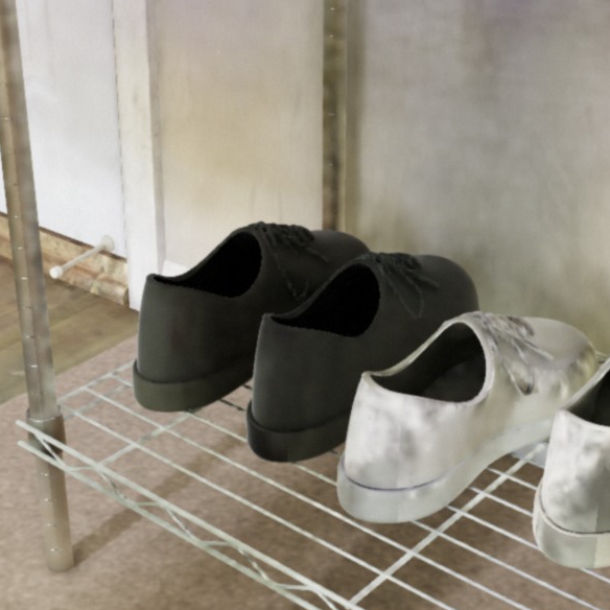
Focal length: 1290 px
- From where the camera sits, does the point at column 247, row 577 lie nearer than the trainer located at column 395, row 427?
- No.
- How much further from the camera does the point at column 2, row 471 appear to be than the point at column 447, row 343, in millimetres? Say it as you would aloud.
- Two hundred two millimetres.
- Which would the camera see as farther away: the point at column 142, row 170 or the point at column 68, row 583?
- The point at column 142, row 170.
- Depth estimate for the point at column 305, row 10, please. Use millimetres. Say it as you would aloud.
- One thousand two hundred thirty-four millimetres.
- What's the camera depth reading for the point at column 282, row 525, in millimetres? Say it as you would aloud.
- One thousand one hundred fifty-three millimetres.
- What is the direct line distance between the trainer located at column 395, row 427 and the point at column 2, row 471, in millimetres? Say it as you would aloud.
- Four hundred ninety-five millimetres.
